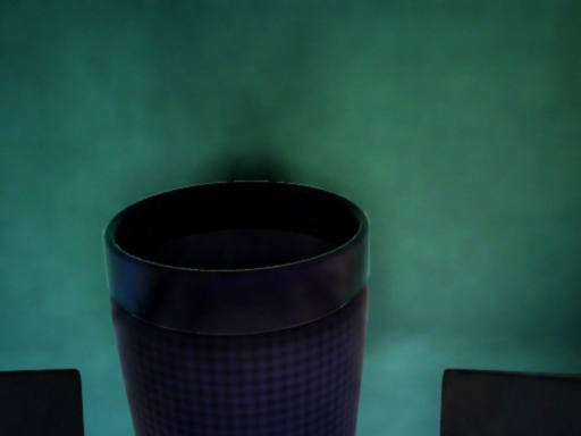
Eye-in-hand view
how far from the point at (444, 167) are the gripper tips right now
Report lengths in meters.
Looks like 0.048 m.
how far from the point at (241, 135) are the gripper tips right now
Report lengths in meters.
Looks like 0.043 m.
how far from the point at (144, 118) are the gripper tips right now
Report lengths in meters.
Looks like 0.049 m.
